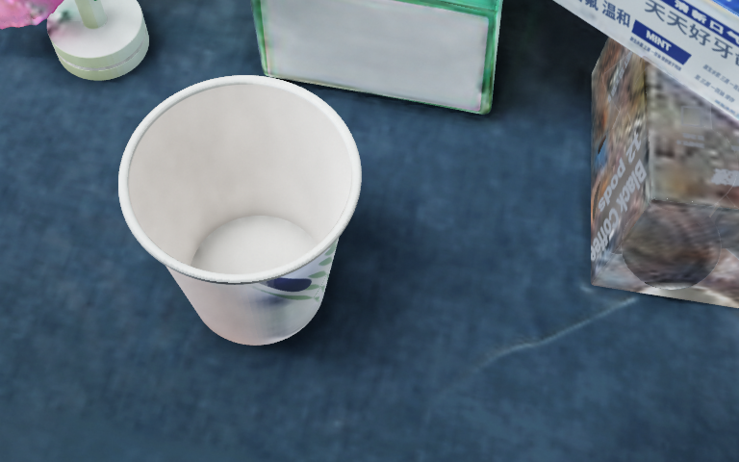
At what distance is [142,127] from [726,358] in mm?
228

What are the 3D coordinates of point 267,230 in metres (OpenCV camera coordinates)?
(-0.039, 0.000, 0.340)

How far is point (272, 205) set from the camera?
337 mm

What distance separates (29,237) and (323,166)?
0.422 ft

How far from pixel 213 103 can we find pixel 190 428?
0.378ft

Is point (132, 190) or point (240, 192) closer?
point (132, 190)

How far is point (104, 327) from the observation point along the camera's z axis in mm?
327

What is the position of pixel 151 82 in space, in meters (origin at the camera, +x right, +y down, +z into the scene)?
(-0.094, -0.064, 0.379)

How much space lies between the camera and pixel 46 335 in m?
0.324

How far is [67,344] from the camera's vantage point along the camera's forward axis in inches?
12.72

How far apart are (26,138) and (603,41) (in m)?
0.256

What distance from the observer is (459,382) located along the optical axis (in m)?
0.322

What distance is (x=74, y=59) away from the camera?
365mm

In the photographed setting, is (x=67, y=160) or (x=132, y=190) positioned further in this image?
(x=67, y=160)

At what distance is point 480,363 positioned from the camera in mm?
326

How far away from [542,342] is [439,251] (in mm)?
53

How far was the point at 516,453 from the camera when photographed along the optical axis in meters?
0.311

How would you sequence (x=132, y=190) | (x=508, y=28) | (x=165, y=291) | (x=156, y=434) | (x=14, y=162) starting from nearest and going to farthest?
(x=132, y=190)
(x=156, y=434)
(x=165, y=291)
(x=14, y=162)
(x=508, y=28)

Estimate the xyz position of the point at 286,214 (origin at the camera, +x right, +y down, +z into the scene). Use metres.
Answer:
(-0.032, -0.007, 0.339)

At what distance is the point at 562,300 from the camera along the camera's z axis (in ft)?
1.111

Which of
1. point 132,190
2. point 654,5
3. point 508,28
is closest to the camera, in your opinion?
point 132,190

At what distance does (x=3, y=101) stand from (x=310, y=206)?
0.149m

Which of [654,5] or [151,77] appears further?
[151,77]
